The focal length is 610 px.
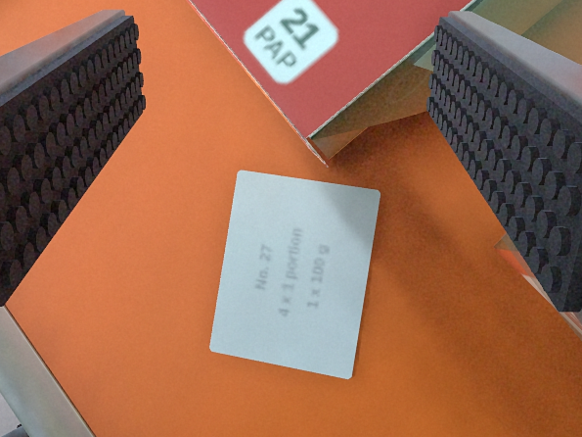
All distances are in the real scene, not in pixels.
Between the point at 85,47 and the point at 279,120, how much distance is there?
11.6cm

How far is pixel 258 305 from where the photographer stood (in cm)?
20.4

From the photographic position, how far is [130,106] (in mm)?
120

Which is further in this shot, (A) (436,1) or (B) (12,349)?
(B) (12,349)

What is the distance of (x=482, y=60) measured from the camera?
0.311 feet

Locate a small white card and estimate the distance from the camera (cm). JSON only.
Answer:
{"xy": [274, 295], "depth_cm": 20.3}

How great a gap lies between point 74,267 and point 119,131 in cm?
12.2

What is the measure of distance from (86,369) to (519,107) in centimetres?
18.4

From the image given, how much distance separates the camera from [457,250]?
19.6cm

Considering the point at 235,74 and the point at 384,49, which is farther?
the point at 235,74

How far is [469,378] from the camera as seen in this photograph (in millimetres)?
194

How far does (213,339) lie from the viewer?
20.6 cm

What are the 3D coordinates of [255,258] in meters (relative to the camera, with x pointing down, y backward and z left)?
(0.013, -0.205, 0.012)

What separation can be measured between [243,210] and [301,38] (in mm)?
72

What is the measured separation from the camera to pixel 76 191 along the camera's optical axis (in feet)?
0.289

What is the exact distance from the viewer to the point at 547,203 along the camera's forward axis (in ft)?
0.233

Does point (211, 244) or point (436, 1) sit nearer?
point (436, 1)

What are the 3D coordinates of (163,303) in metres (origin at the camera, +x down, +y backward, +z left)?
(0.029, -0.212, 0.044)
